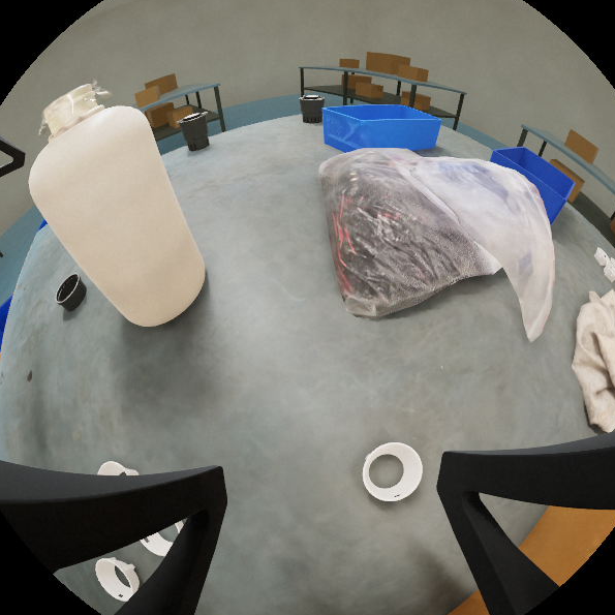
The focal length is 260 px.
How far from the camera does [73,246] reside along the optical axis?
0.119m

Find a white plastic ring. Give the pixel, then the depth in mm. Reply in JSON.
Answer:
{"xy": [408, 460], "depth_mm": 140}

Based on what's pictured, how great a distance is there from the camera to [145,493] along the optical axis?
0.028 m

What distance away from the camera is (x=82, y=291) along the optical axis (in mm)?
235

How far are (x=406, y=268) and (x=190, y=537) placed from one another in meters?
0.220

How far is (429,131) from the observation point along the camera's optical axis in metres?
0.408

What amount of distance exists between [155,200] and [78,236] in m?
0.060

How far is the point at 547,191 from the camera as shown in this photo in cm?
25.1

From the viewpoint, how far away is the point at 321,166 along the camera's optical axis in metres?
0.338

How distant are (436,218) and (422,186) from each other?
0.055 meters

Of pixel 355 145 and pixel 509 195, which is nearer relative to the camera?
pixel 509 195

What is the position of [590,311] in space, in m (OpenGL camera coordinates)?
(0.353, -0.005, -0.179)

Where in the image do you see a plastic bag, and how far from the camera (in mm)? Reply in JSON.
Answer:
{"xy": [406, 232], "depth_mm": 204}

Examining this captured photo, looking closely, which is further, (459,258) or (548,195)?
(548,195)

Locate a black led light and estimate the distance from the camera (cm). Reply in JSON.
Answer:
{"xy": [197, 127], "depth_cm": 42.3}

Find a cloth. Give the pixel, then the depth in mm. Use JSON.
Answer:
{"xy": [596, 332], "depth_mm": 158}

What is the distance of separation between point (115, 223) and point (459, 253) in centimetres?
27.8

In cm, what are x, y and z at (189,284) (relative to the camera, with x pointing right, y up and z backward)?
(-10.4, 2.0, -20.9)

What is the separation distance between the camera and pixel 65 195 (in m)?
0.090

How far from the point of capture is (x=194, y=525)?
1.68 inches

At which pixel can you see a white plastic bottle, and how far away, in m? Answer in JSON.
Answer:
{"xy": [118, 213], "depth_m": 0.122}

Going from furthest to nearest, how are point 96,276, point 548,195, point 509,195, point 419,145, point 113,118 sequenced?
point 419,145 > point 548,195 > point 509,195 > point 96,276 > point 113,118
